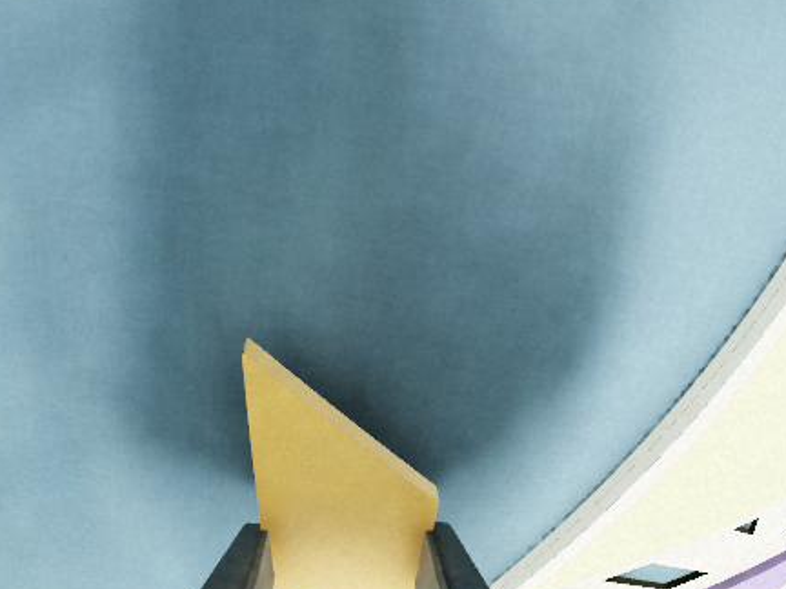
Question: Sideways adjustment for the tangram board seen at (x=697, y=411) (inches)?
Answer: right: 2.7 inches

Question: Given the gripper's current pointing direction, how far ahead of the fingertips is the tangram board seen at (x=697, y=411) (inches)?
Answer: 0.3 inches

Question: In the camera on the hand, the tangram board seen at (x=697, y=411) is how much up or down from the gripper center line (inches)?
Answer: up: 0.9 inches

